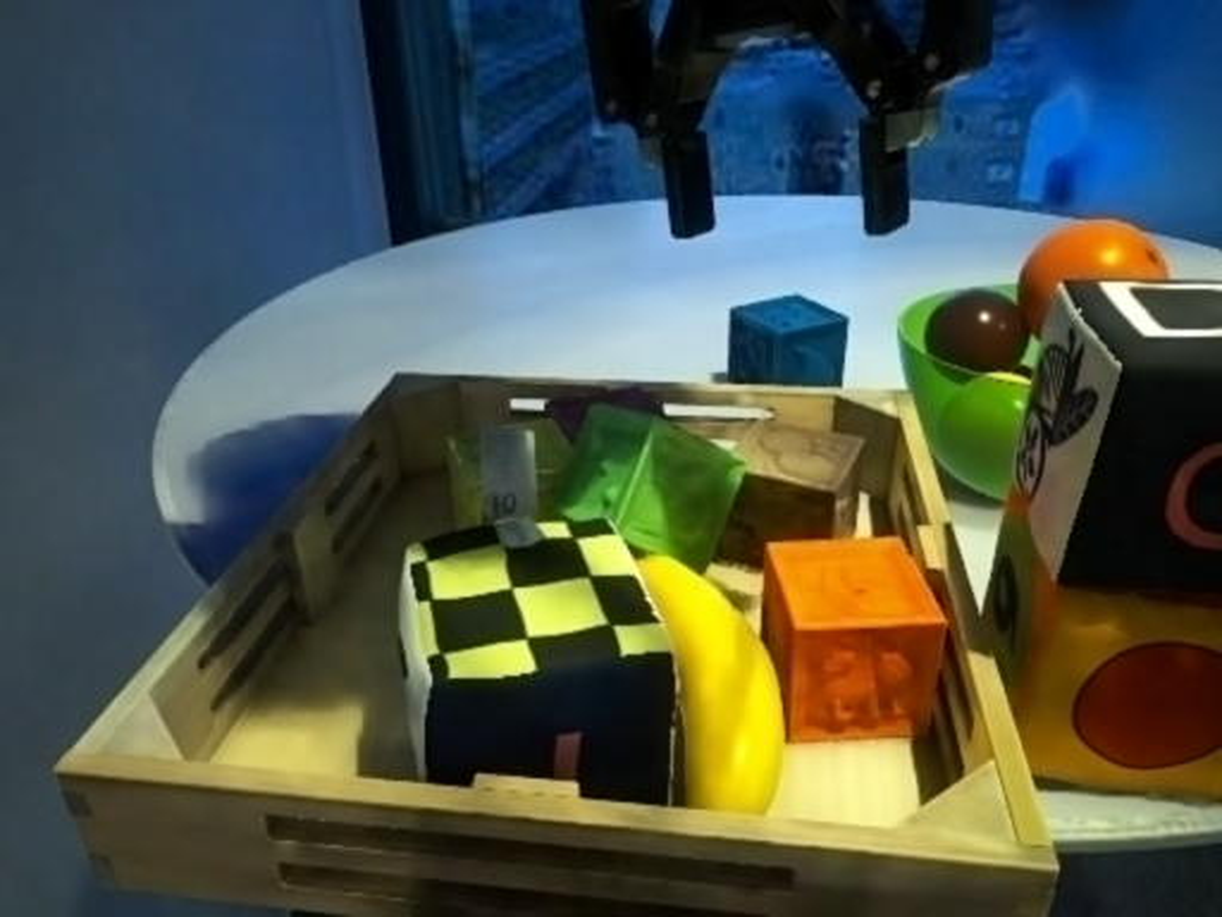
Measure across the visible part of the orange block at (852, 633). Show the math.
Physical size ≈ 7.4 cm
Opposite edges: (848, 539), (858, 740)
Apparent size = sqrt((858 - 848)^2 + (740 - 539)^2) = 201 px
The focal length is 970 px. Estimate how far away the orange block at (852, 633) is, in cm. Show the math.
Distance = focal length * physical size / apparent size = 970 * 7.4 / 201 = 35.7 cm
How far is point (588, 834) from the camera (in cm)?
26.4
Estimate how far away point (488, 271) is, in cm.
88.6
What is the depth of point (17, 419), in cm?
93.7
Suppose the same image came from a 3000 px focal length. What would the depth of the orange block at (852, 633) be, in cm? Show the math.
Distance = focal length * physical size / apparent size = 3000 * 7.4 / 201 = 110.4 cm
